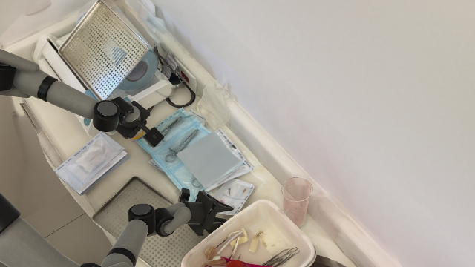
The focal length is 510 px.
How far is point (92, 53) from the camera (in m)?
1.602
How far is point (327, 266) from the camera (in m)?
1.322
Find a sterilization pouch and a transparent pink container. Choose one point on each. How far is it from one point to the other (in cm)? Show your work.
Sterilization pouch: pixel (218, 155), depth ≈ 151.3 cm
Transparent pink container: pixel (297, 215), depth ≈ 132.3 cm
Gap in the image plane ≈ 25.5 cm
Depth gap = 151.3 - 132.3 = 19.0 cm
Total distance = √(gap in the image plane² + depth gap²) = √(25.5² + 19.0²) = 31.8 cm
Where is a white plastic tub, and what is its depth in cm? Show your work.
Position in the image: (258, 212)
Edge pixels: (249, 205), (249, 263)
Size in pixels = 263 - 205 = 58 px
Real size ≈ 14.7 cm
Distance = focal length · real size / size in pixels = 510 · 14.7 / 58 = 129.3 cm
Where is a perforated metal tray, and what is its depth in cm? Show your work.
Position in the image: (60, 50)
Edge pixels: (78, 76), (125, 22)
Size in pixels = √((125 - 78)² + (76 - 22)²) = 72 px
Real size ≈ 22.2 cm
Distance = focal length · real size / size in pixels = 510 · 22.2 / 72 = 157.2 cm
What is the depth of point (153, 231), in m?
1.239
